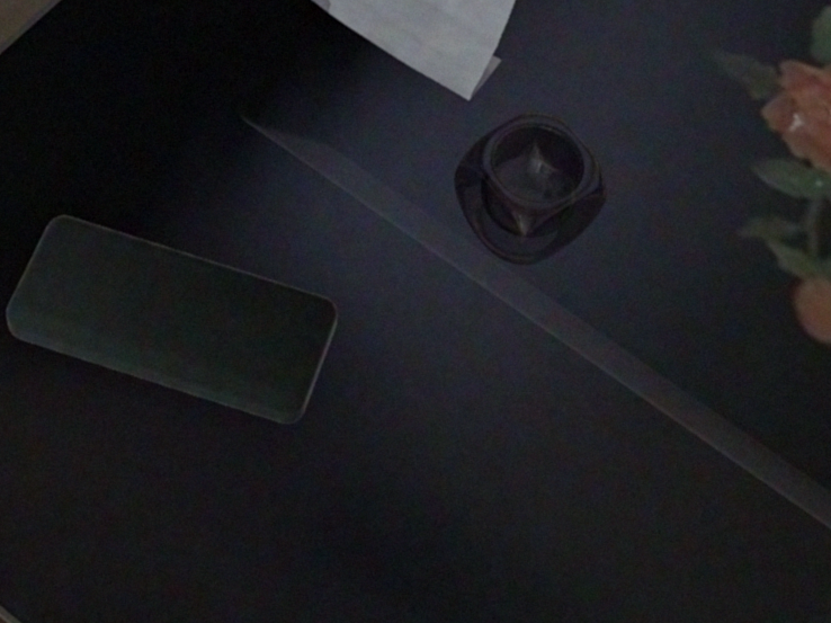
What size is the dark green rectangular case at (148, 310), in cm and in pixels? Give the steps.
Real span ≈ 15.5 cm
Opposite edges: (24, 270), (320, 365)
Span in pixels = sqrt((320 - 24)^2 + (365 - 270)^2) = 311 px
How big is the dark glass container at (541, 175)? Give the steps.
Real span ≈ 7.7 cm
Opposite edges: (473, 230), (586, 144)
Span in pixels = sqrt((586 - 473)^2 + (230 - 144)^2) = 142 px
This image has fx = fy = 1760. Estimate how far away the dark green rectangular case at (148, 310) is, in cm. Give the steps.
Depth = focal length * real span / span in pixels = 1760 * 15.5 / 311 = 87.7 cm
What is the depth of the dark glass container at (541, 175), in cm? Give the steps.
Depth = focal length * real span / span in pixels = 1760 * 7.7 / 142 = 95.4 cm
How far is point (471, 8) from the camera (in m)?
0.981
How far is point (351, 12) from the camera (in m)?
1.011
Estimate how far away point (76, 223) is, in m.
0.896
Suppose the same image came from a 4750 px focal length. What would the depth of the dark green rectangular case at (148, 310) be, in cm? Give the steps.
Depth = focal length * real span / span in pixels = 4750 * 15.5 / 311 = 236.7 cm
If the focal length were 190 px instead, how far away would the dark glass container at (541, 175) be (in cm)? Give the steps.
Depth = focal length * real span / span in pixels = 190 * 7.7 / 142 = 10.3 cm
